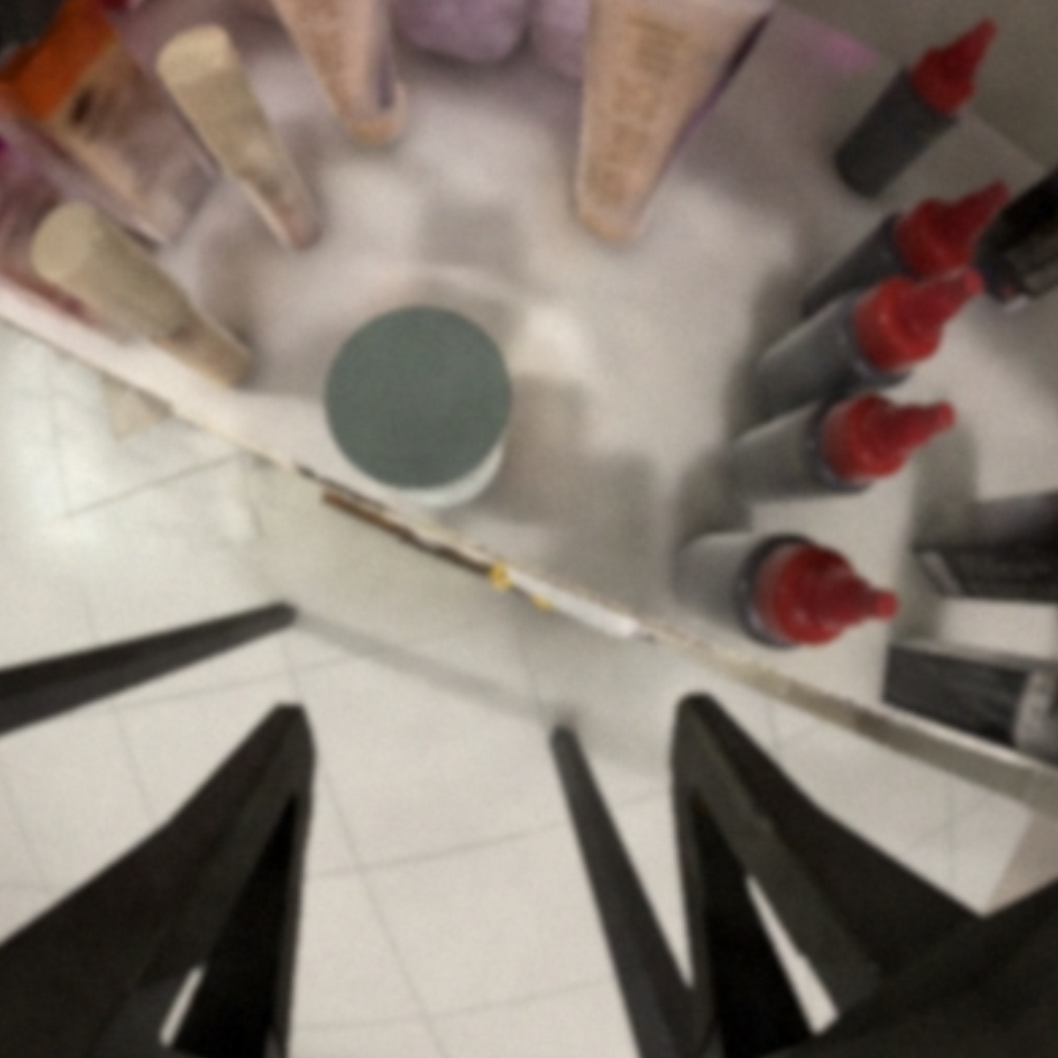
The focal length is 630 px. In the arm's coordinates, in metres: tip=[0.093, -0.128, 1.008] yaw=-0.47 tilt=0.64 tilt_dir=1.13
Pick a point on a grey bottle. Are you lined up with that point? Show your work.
Grey bottle: at (702, 593)
Going straight down, the gripper lands at: (489, 560)
Offset right in the picture ≈ 0.058 m
Offset up in the picture ≈ 0.015 m (measured parallel to the ground, though from here the point appears below the landing spot)
Picture right, in the arm's axes = (cos(yaw), sin(yaw)) = (cos(-0.47), sin(-0.47)) = (0.892, -0.453)
Picture up, in the arm's axes = (-sin(yaw), cos(yaw)) = (0.453, 0.892)
Move = offset right × picture right + offset up × picture up = 0.058 × (0.892, -0.453) + 0.015 × (0.453, 0.892) = (0.059, -0.013) m
Target = tip + move = (0.093, -0.128) + (0.059, -0.013) = (0.152, -0.141) m
Length of the move = √(0.059² + (-0.013)²) = 0.060 m
Lined up (within 0.02 m)? 0.060 ≥ 0.02, so no
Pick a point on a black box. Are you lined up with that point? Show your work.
Black box: at (1056, 212)
Going straight down, the gripper lands at: (489, 560)
Offset right in the picture ≈ 0.209 m
Offset up in the picture ≈ 0.138 m
Picture right, in the arm's axes = (cos(yaw), sin(yaw)) = (cos(-0.47), sin(-0.47)) = (0.892, -0.453)
Picture up, in the arm's axes = (-sin(yaw), cos(yaw)) = (0.453, 0.892)
Move = offset right × picture right + offset up × picture up = 0.209 × (0.892, -0.453) + 0.138 × (0.453, 0.892) = (0.249, 0.028) m
Target = tip + move = (0.093, -0.128) + (0.249, 0.028) = (0.342, -0.100) m
Length of the move = √(0.249² + 0.028²) = 0.251 m
Lined up (within 0.02 m)? 0.251 ≥ 0.02, so no
